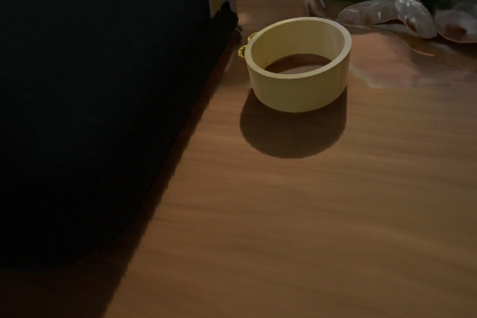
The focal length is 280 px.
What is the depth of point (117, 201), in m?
0.17
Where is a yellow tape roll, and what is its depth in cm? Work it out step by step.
Pixel: (295, 96)
Endpoints: (247, 64), (349, 64)
Size in pixels = 349 - 247 = 102 px
Actual size ≈ 8.1 cm
Distance = focal length · actual size / size in pixels = 280 · 8.1 / 102 = 22.2 cm
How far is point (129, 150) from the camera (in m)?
0.17
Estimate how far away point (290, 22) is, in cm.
26.0
